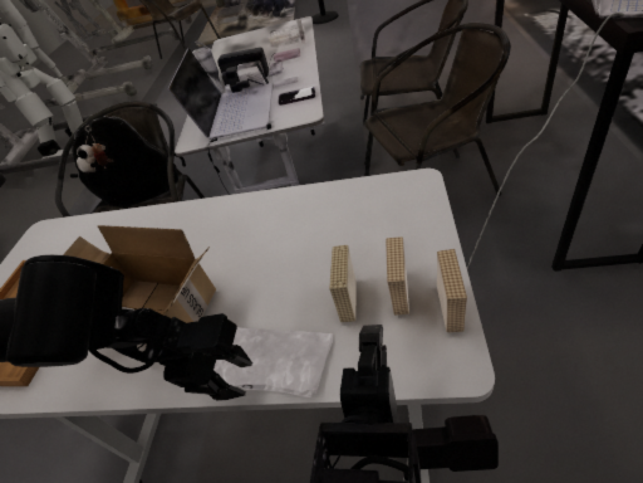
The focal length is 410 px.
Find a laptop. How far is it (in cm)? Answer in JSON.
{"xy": [214, 118], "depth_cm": 166.9}
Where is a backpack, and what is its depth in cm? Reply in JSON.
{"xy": [117, 155], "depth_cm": 170.3}
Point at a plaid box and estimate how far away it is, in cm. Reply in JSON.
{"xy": [342, 283], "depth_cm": 68.8}
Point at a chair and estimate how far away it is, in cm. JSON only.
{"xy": [479, 54], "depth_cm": 172.0}
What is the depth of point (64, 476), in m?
1.479
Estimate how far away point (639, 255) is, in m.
1.581
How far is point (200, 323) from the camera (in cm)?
53.9
